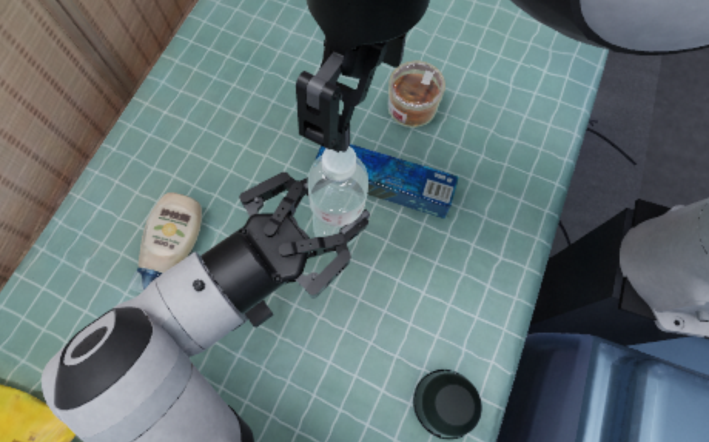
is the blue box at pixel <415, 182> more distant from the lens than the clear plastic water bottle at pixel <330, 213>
yes
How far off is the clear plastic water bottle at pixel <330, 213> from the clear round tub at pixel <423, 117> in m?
0.342
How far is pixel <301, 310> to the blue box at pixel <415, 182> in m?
0.243
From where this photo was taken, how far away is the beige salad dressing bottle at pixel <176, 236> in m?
0.664
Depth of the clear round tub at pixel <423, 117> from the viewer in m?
0.742
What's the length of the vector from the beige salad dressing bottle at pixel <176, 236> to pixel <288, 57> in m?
0.367
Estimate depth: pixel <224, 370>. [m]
0.645
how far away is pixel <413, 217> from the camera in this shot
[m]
0.718
